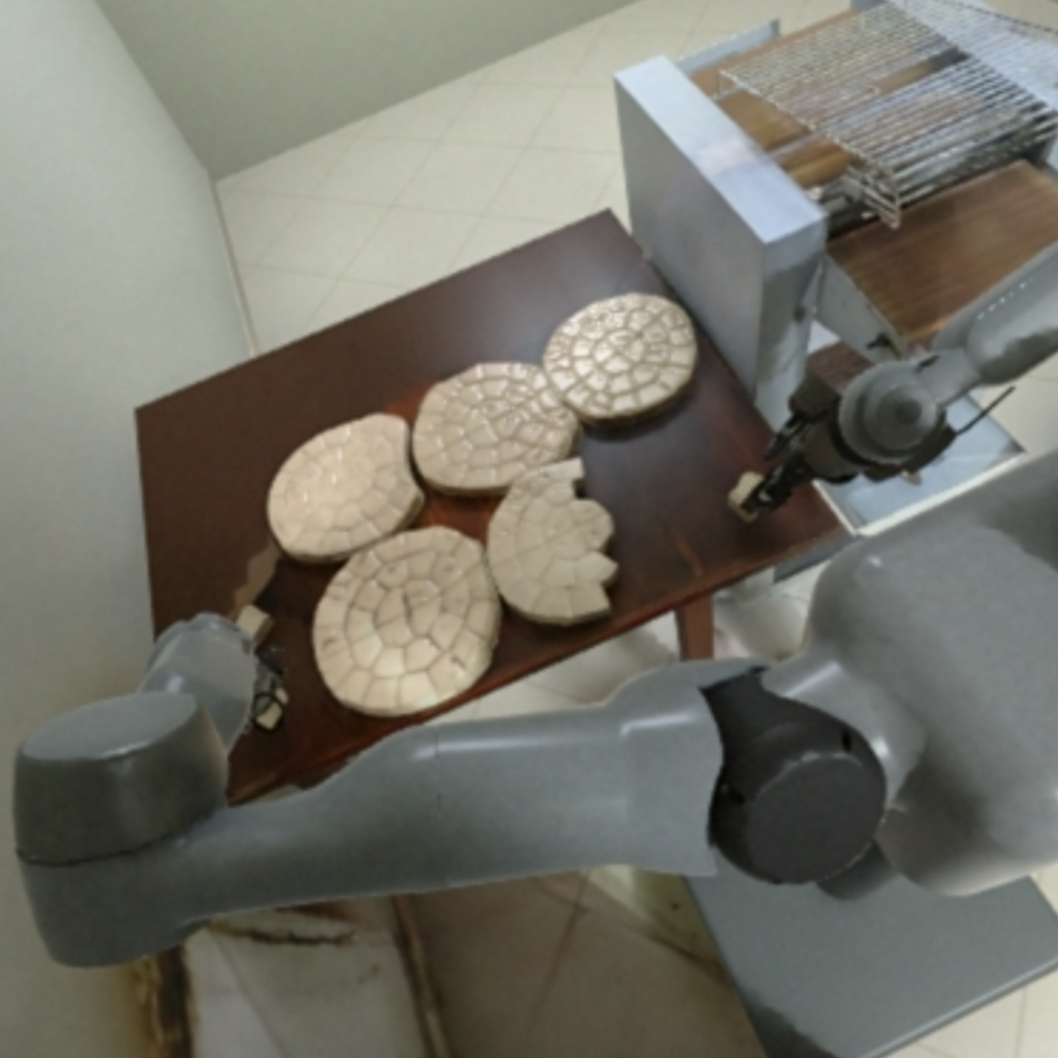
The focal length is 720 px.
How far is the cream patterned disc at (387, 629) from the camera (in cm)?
101.8
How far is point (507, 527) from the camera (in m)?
1.06
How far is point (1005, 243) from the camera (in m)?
0.92
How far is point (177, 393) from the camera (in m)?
1.37
